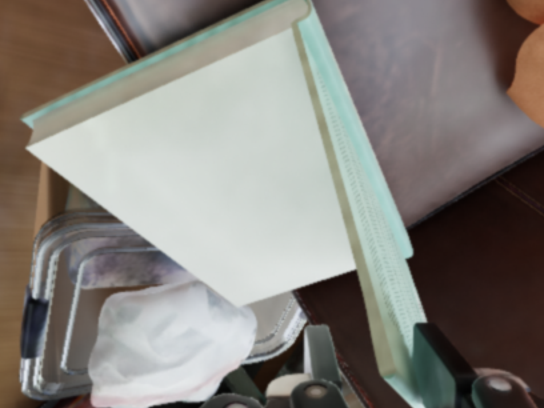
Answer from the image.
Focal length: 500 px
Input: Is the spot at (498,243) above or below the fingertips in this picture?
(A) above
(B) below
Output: A
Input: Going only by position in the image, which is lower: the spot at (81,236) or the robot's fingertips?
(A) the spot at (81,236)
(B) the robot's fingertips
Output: B
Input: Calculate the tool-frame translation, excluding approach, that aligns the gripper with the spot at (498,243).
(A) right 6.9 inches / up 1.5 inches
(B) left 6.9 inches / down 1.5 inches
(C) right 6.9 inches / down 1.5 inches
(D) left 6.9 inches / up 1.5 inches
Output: C
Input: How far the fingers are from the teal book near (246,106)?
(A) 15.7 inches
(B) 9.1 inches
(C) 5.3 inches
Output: C
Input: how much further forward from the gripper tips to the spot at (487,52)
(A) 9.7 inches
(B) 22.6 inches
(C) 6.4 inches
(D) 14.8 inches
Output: C
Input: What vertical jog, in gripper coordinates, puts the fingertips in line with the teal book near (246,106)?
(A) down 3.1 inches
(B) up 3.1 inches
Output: B
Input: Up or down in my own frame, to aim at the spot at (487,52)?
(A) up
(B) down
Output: A
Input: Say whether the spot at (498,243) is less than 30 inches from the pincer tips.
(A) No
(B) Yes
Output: B
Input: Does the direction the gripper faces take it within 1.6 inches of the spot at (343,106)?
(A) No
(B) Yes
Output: A
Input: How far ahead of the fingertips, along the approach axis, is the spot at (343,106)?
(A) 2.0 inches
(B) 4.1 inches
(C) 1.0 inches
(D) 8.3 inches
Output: B
